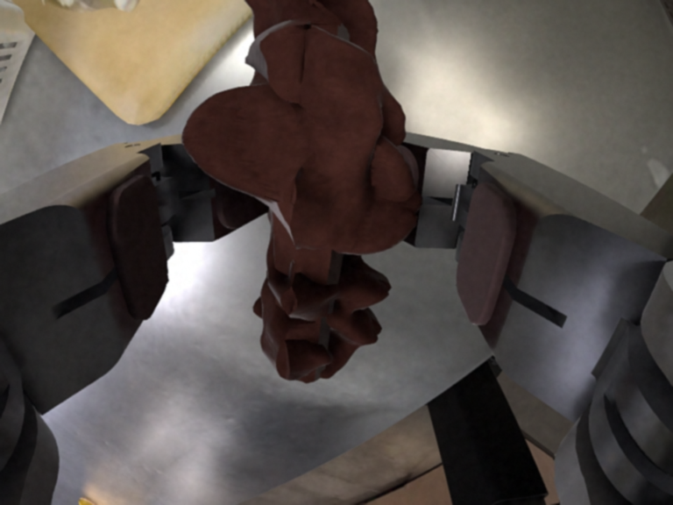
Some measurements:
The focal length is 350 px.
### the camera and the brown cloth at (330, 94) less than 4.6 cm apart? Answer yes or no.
No

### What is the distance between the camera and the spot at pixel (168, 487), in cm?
43.1 cm

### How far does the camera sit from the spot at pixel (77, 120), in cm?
20.0 cm

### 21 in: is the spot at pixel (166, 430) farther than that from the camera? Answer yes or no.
No

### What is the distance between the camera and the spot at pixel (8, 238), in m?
0.036 m

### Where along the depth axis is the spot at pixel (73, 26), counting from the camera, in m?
0.151 m

